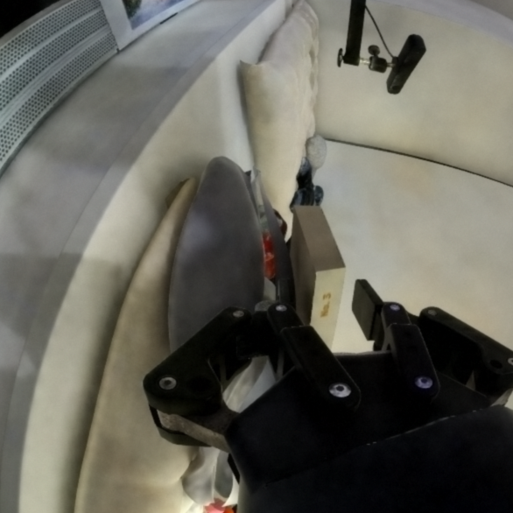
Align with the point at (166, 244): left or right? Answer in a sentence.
With the gripper as reference, the point at (166, 244) sits to the left.
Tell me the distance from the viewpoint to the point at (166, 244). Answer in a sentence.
The point at (166, 244) appears at a camera distance of 6.7 inches.
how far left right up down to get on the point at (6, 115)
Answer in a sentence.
To center the point at (6, 115) on the tool axis, the gripper moves 12.1 inches to the left and 6.1 inches up.
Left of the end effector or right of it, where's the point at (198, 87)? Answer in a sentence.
To grasp the point at (198, 87), the jaws have to slide left.
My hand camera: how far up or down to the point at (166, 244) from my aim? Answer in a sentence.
The vertical component of the point at (166, 244)'s offset from the gripper axis, in the wrist image, is 1.1 inches up.
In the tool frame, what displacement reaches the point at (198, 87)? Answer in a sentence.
The hand-frame displacement from the fingertips to the point at (198, 87) is 3.7 inches to the left, 5.8 inches up and 2.9 inches forward.
